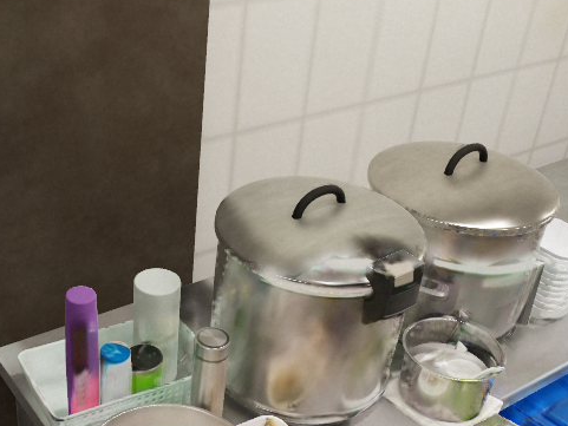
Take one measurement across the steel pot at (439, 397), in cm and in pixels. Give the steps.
Real span: about 18.2 cm
Edges: (403, 347), (489, 390)
Apparent span = sqrt((489 - 403)^2 + (390 - 347)^2) = 96 px
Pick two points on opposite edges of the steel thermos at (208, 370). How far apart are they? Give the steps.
Real span: about 6.1 cm
Edges: (192, 370), (226, 372)
Apparent span = sqrt((226 - 192)^2 + (372 - 370)^2) = 34 px
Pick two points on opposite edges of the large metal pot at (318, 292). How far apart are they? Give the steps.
Real span: about 47.7 cm
Edges: (314, 423), (322, 177)
Apparent span = sqrt((322 - 314)^2 + (423 - 177)^2) = 246 px
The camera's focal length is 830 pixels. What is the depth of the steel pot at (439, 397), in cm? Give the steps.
Distance = focal length * real span / apparent span = 830 * 18.2 / 96 = 157.4 cm
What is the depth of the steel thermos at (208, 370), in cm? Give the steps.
Distance = focal length * real span / apparent span = 830 * 6.1 / 34 = 148.9 cm
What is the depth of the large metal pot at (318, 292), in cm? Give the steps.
Distance = focal length * real span / apparent span = 830 * 47.7 / 246 = 160.9 cm
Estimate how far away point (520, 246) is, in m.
1.656
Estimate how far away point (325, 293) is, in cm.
139.7
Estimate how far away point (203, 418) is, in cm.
146.3
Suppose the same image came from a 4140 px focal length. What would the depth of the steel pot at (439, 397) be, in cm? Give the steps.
Distance = focal length * real span / apparent span = 4140 * 18.2 / 96 = 784.9 cm
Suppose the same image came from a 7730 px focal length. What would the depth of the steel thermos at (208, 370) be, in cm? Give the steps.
Distance = focal length * real span / apparent span = 7730 * 6.1 / 34 = 1386.9 cm
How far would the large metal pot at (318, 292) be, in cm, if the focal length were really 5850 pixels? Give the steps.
Distance = focal length * real span / apparent span = 5850 * 47.7 / 246 = 1134.3 cm
